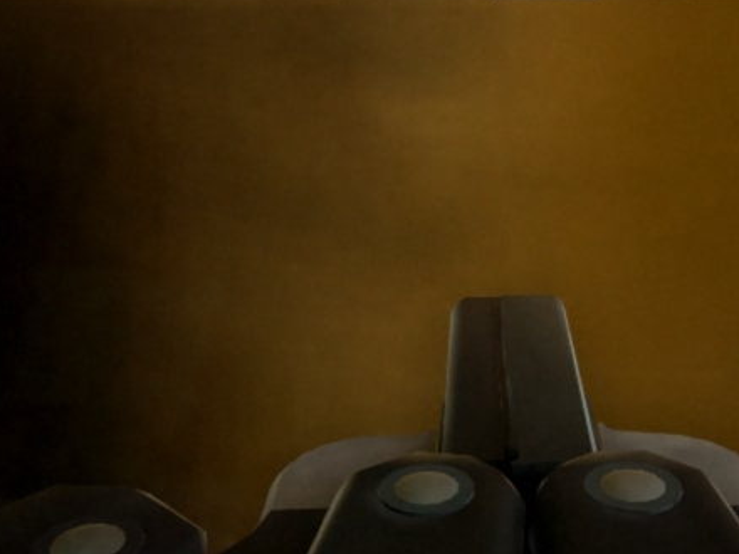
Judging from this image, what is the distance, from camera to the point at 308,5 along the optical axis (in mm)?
225

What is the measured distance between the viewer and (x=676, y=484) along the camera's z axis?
62mm

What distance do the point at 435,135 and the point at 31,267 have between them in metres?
0.066

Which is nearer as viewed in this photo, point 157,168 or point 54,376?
point 54,376

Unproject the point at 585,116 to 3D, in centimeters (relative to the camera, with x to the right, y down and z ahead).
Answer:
(3.7, -2.7, 17.8)

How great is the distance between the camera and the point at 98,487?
0.065 m

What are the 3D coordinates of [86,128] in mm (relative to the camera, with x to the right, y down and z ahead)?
(-47, -25, 183)

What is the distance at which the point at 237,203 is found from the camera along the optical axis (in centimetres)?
16.1

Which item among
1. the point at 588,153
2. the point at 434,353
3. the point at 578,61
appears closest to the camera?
the point at 434,353

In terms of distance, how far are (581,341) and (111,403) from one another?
0.056 m

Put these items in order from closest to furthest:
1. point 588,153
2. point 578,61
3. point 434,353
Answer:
point 434,353 < point 588,153 < point 578,61

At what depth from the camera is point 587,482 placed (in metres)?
0.063

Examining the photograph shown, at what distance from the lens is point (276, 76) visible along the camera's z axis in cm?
19.7

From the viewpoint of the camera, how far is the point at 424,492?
0.063m

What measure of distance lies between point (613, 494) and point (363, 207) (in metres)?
0.101

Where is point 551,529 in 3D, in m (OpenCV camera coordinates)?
(0.010, 0.014, 0.060)

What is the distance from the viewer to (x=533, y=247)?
0.147m

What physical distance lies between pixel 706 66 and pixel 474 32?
0.151ft

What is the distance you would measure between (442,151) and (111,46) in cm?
7.8

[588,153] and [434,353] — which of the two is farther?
[588,153]

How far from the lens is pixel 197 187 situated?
0.165m

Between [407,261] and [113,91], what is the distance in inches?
3.01
